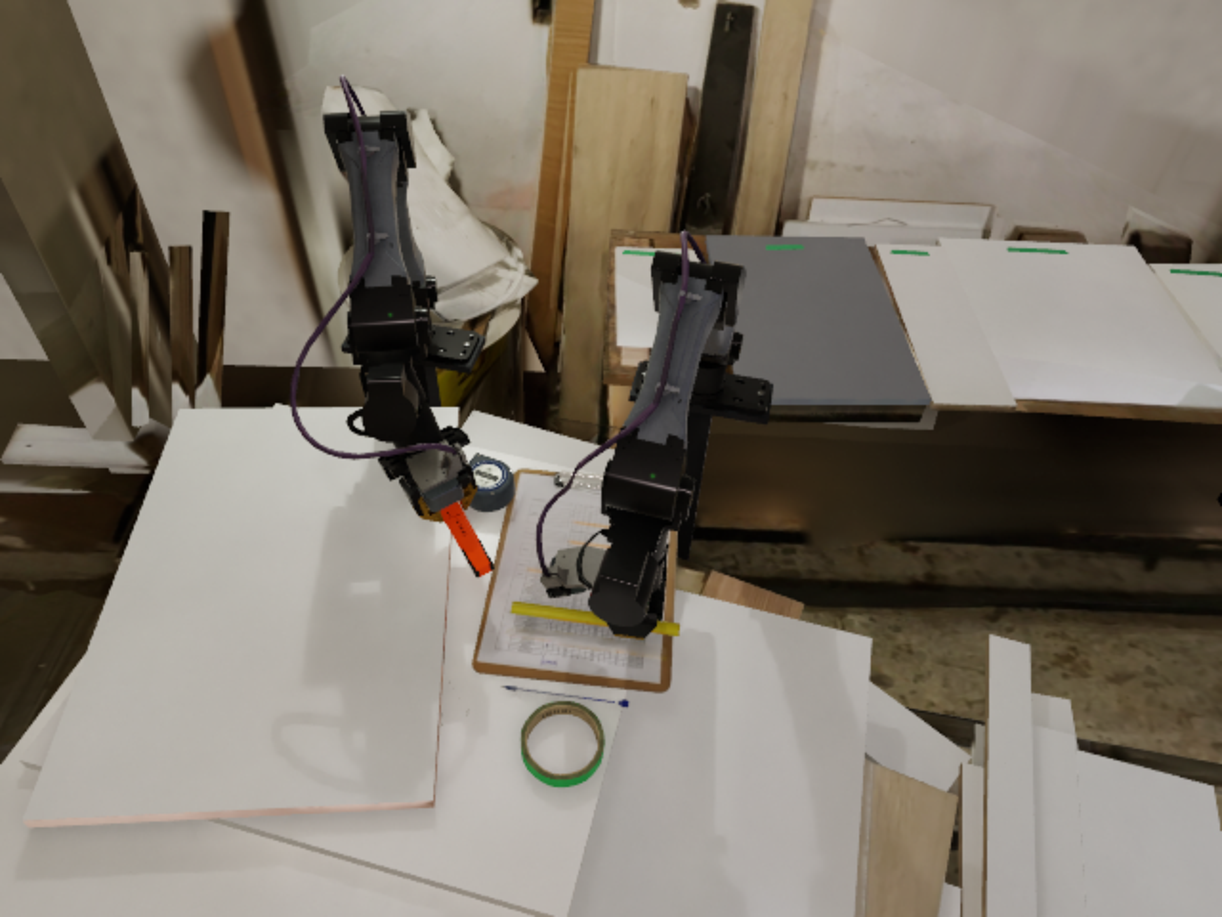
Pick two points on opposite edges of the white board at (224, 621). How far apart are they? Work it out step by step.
Physical span ≈ 39.3 cm
Opposite edges: (101, 614), (444, 635)
Span in the image = √((444 − 101)² + (635 − 614)²) = 344 px
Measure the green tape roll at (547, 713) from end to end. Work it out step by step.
Physical span ≈ 9.1 cm
Opposite edges: (563, 701), (563, 786)
Span in the image = 786 − 701 = 85 px
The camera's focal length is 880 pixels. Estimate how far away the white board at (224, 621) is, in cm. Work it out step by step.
Distance = focal length × physical span / span in the image = 880 × 39.3 / 344 = 100.5 cm
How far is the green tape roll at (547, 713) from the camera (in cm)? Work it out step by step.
Distance = focal length × physical span / span in the image = 880 × 9.1 / 85 = 94.2 cm
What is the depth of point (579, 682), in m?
1.00
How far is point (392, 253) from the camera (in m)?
0.97
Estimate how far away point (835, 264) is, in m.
2.05
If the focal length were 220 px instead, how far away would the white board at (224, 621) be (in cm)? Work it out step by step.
Distance = focal length × physical span / span in the image = 220 × 39.3 / 344 = 25.1 cm
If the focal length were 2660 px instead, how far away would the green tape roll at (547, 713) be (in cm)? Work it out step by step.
Distance = focal length × physical span / span in the image = 2660 × 9.1 / 85 = 284.8 cm
